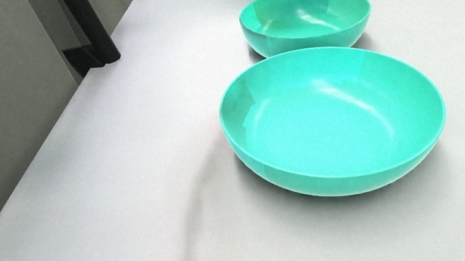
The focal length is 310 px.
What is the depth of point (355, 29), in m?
0.299
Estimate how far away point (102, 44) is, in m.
0.380
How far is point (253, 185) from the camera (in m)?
0.222
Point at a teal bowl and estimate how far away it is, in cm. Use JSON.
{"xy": [302, 133], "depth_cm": 25.0}
